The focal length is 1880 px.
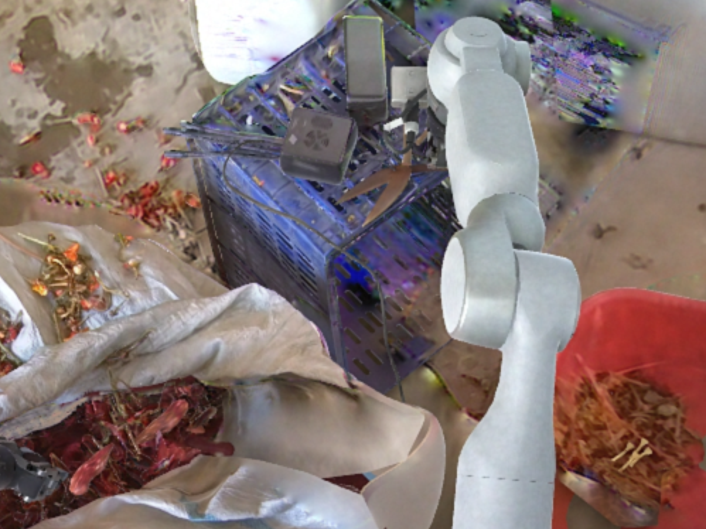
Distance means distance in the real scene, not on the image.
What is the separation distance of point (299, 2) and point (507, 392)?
1.169m

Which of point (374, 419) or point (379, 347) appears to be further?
point (379, 347)

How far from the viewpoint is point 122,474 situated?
2238 millimetres

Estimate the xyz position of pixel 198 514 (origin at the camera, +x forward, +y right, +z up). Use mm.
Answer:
(2085, -171, -277)

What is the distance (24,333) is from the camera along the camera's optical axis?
223.5 cm

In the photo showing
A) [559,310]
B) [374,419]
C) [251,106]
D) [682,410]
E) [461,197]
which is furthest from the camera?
[682,410]

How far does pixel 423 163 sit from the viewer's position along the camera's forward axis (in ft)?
7.583

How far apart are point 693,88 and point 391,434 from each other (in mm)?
879

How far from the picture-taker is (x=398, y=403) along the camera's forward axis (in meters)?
2.117

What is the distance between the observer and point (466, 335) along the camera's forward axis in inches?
65.75

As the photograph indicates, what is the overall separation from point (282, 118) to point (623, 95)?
2.169ft

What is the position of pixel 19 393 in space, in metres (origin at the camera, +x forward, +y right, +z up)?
(2.147, -0.380, -0.147)

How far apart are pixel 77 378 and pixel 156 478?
6.04 inches

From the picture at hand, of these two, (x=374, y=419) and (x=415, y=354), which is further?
(x=415, y=354)

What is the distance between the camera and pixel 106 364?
221.5 centimetres

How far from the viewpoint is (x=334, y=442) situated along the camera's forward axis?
85.63 inches

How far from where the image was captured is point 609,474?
8.347ft
